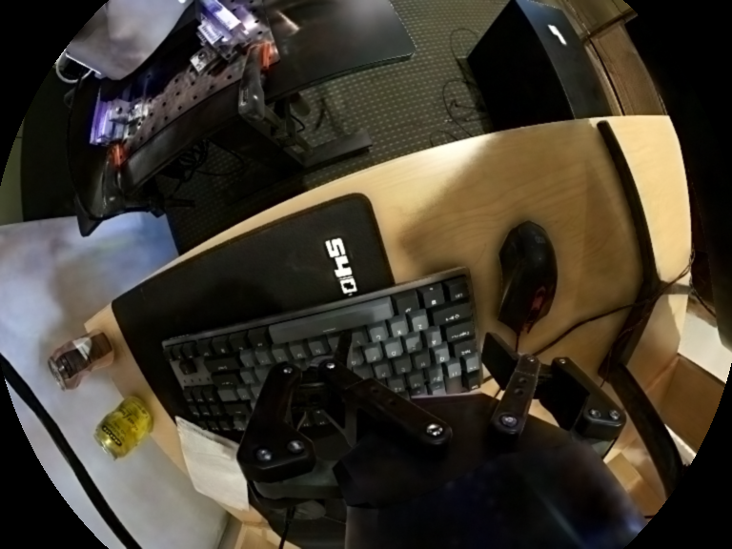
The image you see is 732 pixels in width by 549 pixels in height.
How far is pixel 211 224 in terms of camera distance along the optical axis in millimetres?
987

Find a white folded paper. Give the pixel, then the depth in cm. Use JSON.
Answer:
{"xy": [198, 453], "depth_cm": 30.5}

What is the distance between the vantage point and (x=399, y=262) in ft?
0.799

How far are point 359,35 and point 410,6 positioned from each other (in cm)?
115.1

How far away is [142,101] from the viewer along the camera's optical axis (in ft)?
0.663

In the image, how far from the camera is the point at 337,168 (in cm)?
94.6

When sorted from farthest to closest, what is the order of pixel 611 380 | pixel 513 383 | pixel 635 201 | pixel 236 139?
pixel 236 139
pixel 611 380
pixel 635 201
pixel 513 383

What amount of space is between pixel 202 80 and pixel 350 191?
0.819ft

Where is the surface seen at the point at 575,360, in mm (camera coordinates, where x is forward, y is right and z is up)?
(275, 303, -125)

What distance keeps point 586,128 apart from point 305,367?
0.437m

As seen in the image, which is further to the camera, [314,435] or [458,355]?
[314,435]

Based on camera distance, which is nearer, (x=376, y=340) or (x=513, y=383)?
(x=513, y=383)

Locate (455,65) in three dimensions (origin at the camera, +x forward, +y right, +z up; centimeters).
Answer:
(82.9, 39.0, 91.6)

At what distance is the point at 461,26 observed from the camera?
30.18 inches

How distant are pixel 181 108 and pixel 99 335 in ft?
1.187

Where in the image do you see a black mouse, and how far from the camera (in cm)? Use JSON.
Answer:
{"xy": [519, 273], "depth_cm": 21.5}

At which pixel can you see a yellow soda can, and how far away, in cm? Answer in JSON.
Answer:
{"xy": [115, 429], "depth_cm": 21.1}

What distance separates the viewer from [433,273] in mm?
246

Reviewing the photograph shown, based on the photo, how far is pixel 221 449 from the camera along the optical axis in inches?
11.67

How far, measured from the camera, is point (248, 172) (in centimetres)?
94.0
